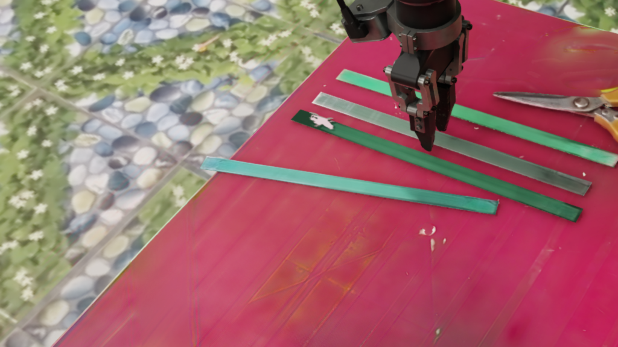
Q: nearer the camera? the point at (444,12) or the teal green strip seen at (356,185)
A: The point at (444,12)
Q: Please compute the straight-line distance between the light green strip seen at (550,139) and the orange handled scissors seen at (591,107). Report lengths in centimeters.
A: About 5.3 centimeters
Q: Estimate how far the point at (546,208) lies from the point at (615,92) in the physical scene. Report lengths in centimeters.
A: About 15.4 centimeters
Q: What's the range from the camera to the light green strip seen at (550,139) (centimeters)?
A: About 82.3 centimeters
Q: I want to know how far the orange handled scissors seen at (591,107) is from the camera. Report lengths in centimeters.
A: About 83.4 centimeters
Q: Find the distance between the point at (465,197) and the camera. Report lengths in centimeters.
A: About 79.3 centimeters
Q: Depth reading at the point at (514,132) (centimeters)?
A: About 83.6 centimeters
